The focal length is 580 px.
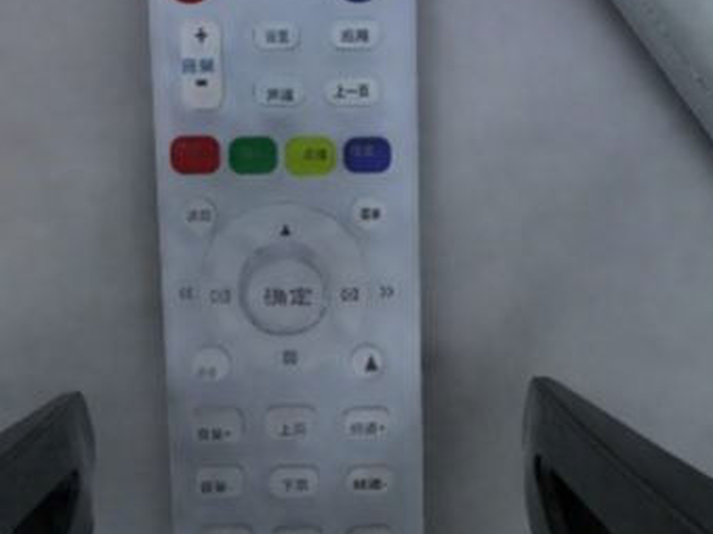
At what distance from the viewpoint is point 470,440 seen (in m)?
0.139

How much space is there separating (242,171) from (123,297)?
0.047 m

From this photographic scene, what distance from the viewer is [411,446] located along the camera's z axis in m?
0.115

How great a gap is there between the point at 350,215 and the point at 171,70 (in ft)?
0.136

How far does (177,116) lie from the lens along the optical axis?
10.1 centimetres

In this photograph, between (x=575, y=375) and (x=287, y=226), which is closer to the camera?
(x=287, y=226)

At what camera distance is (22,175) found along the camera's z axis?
0.121m

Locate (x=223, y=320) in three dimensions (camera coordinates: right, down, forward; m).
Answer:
(-0.025, 0.009, 0.107)

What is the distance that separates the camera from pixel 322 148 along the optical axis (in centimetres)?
10.2

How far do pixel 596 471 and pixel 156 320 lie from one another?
0.092 metres

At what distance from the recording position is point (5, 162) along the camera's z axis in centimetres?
12.0

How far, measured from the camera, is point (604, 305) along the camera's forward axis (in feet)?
0.443

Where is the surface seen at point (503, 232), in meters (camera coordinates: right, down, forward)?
(0.033, -0.008, 0.130)

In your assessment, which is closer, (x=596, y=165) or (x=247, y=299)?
(x=247, y=299)

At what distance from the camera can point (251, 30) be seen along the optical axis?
0.324ft

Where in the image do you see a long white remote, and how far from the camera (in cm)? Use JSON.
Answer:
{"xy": [263, 268], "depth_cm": 10.5}

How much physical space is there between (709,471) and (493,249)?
75 millimetres
